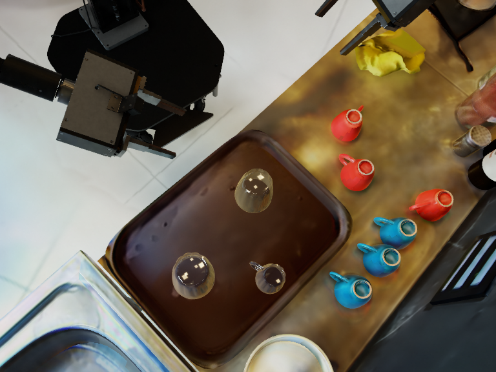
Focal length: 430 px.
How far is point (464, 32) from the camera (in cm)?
102.6
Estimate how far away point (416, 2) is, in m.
0.585
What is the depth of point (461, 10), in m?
1.048
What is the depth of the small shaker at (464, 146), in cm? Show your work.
Physical size ~ 4.5 cm
Edge pixels: (457, 138), (471, 154)
Size in the image = sqrt((471 - 457)**2 + (154 - 138)**2) = 21 px
Distance = focal length * physical size / size in the image = 430 * 4.5 / 21 = 92.1 cm
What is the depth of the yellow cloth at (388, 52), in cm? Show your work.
Physical size ~ 16.9 cm
Edge pixels: (355, 56), (425, 49)
Size in the image = sqrt((425 - 355)**2 + (56 - 49)**2) = 70 px
Distance = focal length * physical size / size in the image = 430 * 16.9 / 70 = 103.8 cm
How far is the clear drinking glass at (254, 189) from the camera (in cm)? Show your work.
Physical size ~ 7.0 cm
Edge pixels: (239, 182), (271, 198)
Size in the image = sqrt((271 - 239)**2 + (198 - 182)**2) = 36 px
Distance = focal length * physical size / size in the image = 430 * 7.0 / 36 = 83.6 cm
